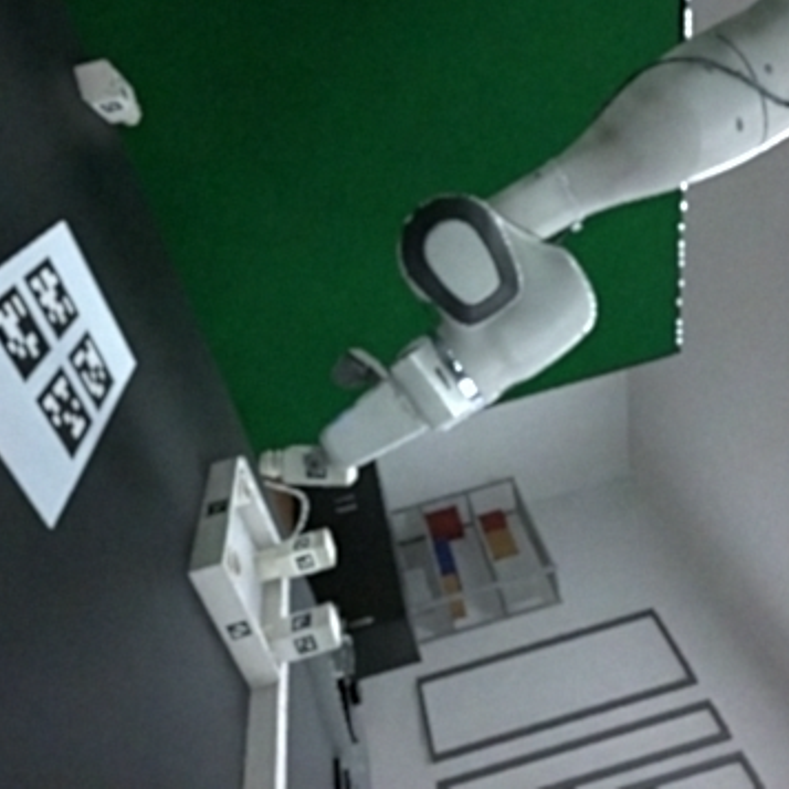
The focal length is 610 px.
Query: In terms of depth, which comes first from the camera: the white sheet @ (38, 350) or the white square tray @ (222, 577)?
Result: the white sheet
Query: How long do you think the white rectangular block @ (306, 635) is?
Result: 7 cm
